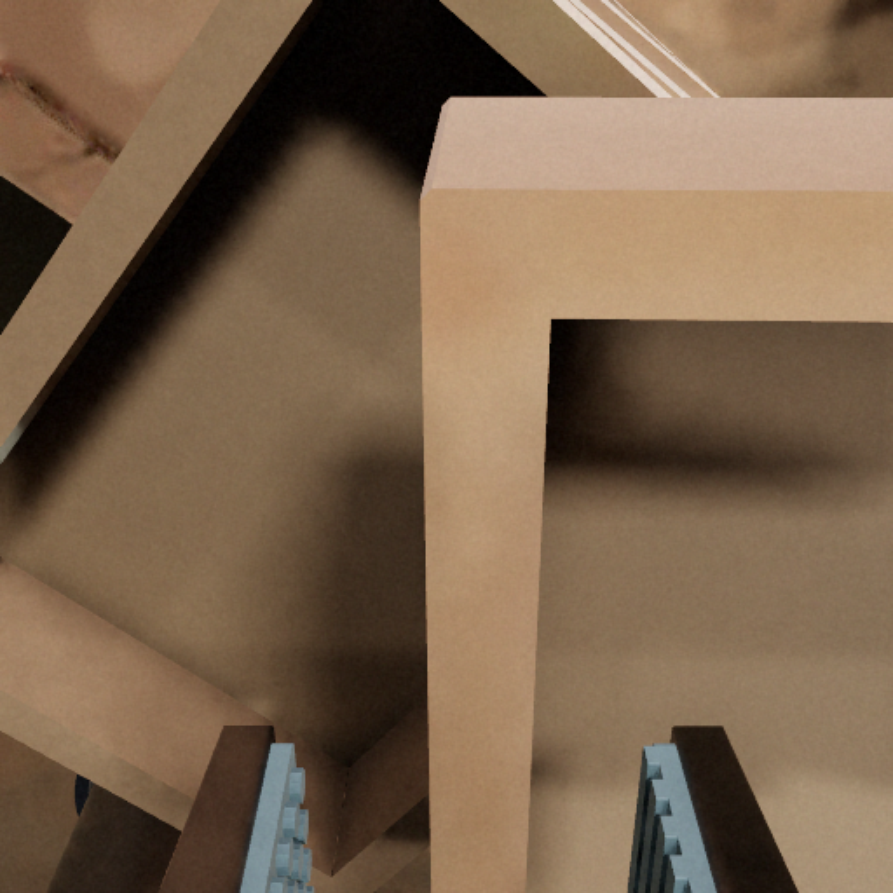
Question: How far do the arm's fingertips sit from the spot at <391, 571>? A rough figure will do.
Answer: 0.13 m

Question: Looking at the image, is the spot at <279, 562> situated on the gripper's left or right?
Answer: Left

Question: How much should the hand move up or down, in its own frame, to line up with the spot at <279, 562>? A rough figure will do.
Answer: Down 0.05 m

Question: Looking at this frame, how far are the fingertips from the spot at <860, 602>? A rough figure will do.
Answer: 0.06 m

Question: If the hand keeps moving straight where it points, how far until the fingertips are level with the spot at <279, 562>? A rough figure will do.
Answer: 0.12 m

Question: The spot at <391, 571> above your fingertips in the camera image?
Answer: Yes

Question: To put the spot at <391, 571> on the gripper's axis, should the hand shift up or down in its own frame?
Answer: Down

